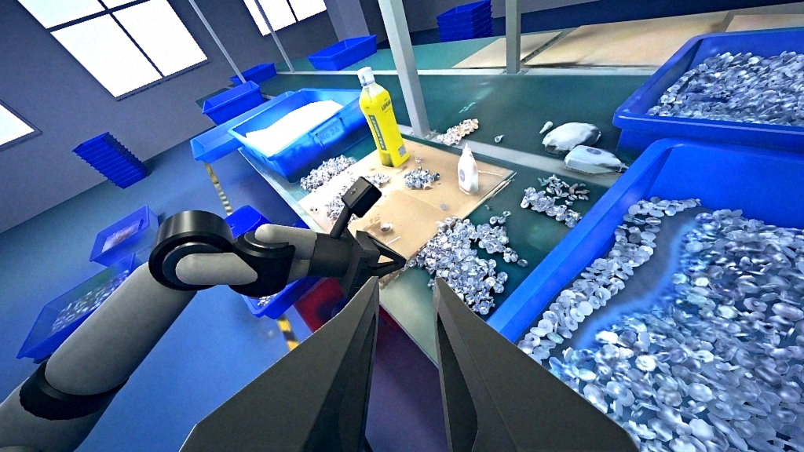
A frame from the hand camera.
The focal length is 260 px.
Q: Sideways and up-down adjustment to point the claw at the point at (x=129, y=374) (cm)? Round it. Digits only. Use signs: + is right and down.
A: (-27, +17)
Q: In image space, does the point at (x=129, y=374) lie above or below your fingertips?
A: Below
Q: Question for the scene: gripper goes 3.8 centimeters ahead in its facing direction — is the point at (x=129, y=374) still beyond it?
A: Yes
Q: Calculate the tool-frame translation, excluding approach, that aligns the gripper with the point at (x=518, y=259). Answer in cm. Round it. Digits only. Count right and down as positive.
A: (+17, +16)
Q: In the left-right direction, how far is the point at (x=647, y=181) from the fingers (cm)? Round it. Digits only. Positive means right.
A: +33
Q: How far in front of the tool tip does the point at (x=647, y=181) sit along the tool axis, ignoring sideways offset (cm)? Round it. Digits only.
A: 25
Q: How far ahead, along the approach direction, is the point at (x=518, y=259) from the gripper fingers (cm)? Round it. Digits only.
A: 24
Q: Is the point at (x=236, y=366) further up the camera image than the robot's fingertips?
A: No
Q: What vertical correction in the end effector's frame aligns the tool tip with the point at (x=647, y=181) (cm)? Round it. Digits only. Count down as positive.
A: +4
